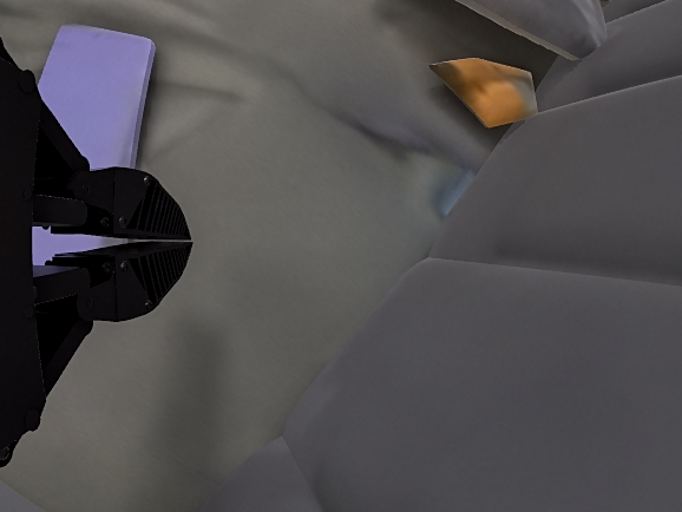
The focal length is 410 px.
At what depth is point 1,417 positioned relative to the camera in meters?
0.055

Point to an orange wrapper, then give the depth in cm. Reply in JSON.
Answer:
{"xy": [513, 96], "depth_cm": 27.7}

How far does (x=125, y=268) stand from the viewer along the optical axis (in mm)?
121

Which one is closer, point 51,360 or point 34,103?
point 34,103

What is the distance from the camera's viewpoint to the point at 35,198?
0.263 feet

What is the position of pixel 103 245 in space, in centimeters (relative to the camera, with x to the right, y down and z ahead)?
(-13.1, -0.6, 19.9)

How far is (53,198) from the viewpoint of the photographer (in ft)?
0.285

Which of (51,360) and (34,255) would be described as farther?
(34,255)

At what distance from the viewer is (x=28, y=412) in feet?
0.206

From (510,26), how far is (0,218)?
0.330 meters

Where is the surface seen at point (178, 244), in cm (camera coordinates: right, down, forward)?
(-6.8, -0.5, 16.3)

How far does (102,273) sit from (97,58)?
0.511 feet

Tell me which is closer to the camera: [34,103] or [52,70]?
[34,103]

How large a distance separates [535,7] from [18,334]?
340mm

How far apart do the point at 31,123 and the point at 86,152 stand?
154mm

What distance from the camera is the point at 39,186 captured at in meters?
0.097

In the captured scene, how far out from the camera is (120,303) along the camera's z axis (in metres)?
0.120

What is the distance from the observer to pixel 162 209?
151mm
